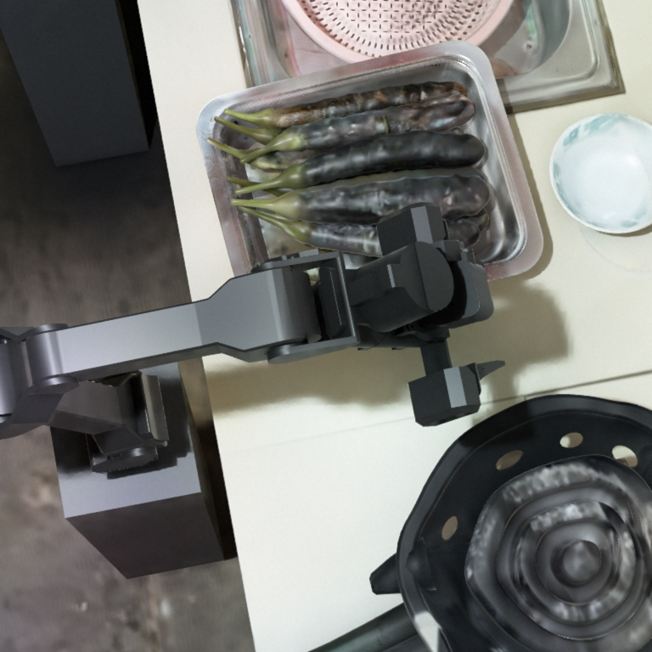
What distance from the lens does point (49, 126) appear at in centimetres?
252.6

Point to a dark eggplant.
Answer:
(457, 154)

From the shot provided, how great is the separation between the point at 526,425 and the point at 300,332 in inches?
16.93

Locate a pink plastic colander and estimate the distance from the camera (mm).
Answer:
(496, 15), 1985 mm

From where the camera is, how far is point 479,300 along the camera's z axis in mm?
1481

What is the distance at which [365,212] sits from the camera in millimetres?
1835

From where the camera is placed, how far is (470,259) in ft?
4.91

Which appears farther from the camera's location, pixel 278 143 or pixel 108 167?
pixel 108 167

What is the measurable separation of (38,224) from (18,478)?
1.238 ft

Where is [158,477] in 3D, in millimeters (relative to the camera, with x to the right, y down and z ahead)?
(-171, 155, 1851)

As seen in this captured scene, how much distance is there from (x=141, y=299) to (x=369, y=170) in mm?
863

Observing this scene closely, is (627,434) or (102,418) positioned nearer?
(102,418)

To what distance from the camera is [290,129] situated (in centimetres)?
186.7

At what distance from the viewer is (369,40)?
2.08 metres

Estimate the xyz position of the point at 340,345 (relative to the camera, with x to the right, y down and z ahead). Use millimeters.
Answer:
(11, 16, 1431)

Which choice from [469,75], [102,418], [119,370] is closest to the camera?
[119,370]

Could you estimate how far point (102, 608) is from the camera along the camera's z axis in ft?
8.40

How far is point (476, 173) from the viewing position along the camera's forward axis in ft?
6.16

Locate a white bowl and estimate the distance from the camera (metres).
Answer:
[614, 177], 1.924 metres

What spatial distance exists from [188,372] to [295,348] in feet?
4.03
